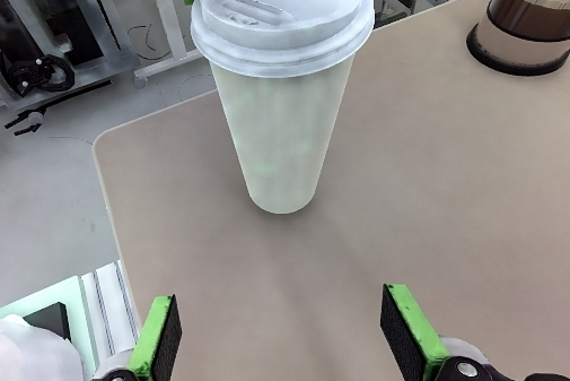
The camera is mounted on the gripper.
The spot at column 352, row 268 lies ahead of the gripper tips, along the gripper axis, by 12.2 cm.
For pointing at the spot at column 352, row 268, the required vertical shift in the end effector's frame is down.
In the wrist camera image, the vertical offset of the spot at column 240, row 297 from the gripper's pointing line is 8.8 cm down.
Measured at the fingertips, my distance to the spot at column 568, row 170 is 33.6 cm.
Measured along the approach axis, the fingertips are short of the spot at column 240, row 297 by 10.7 cm.
